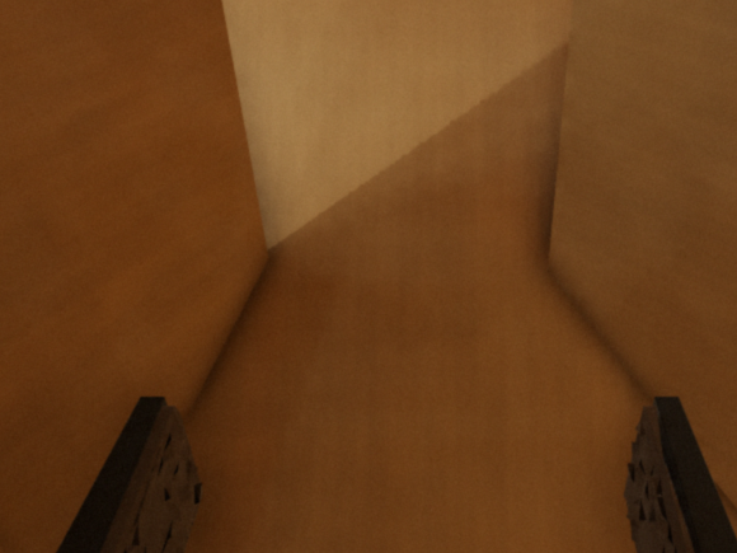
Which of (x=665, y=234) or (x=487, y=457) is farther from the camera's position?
(x=487, y=457)

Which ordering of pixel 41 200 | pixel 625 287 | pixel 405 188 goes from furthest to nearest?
pixel 405 188, pixel 625 287, pixel 41 200

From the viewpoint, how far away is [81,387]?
15.5 centimetres

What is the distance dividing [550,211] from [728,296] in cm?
5.3

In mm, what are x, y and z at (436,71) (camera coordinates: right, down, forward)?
(18, -54, 194)

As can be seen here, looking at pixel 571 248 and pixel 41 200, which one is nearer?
pixel 41 200

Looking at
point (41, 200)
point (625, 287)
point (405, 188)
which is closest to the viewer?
point (41, 200)

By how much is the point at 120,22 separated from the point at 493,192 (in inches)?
3.70

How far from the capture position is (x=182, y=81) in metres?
0.150

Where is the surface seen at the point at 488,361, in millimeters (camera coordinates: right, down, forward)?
(29, 21, 179)

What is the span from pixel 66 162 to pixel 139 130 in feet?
0.050

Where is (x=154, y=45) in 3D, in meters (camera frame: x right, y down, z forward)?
(-0.039, -0.043, 0.142)

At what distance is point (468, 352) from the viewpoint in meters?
0.180

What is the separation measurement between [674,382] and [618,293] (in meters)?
0.024

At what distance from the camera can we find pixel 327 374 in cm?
18.2

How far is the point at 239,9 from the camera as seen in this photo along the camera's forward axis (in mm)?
202

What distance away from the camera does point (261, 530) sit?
0.581 feet

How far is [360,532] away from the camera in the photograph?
17.5 cm

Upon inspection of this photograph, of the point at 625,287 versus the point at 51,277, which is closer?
the point at 51,277

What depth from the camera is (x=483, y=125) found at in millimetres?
190

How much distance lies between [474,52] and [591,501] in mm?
117

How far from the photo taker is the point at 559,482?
17.2cm
